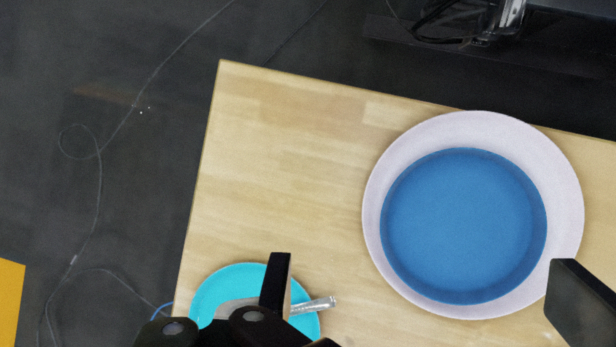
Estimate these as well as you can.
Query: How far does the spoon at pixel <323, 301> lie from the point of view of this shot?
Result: 22.1 inches.
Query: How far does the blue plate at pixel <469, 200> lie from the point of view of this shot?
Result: 21.1 inches.
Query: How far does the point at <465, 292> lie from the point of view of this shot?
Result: 21.5 inches.
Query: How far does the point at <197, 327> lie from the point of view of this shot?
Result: 4.2 inches.
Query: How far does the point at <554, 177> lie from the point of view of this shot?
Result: 20.4 inches.
